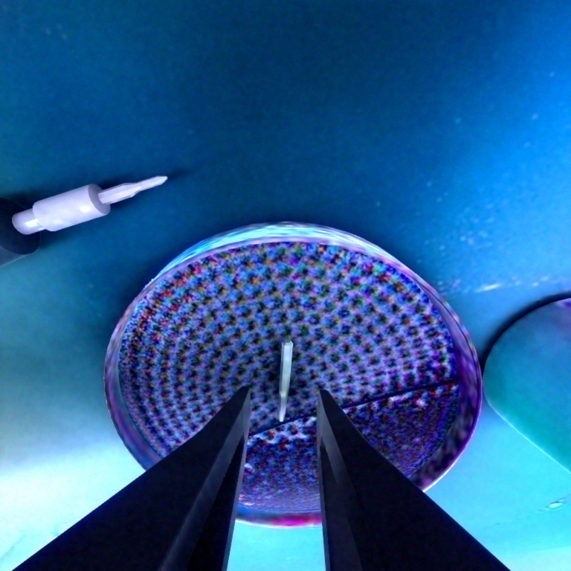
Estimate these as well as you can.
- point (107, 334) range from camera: 125 mm.
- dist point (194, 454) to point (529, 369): 107 mm.
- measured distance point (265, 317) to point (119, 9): 96 mm.
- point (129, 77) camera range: 91 mm.
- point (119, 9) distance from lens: 85 mm.
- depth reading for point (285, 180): 101 mm.
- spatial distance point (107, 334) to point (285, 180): 92 mm.
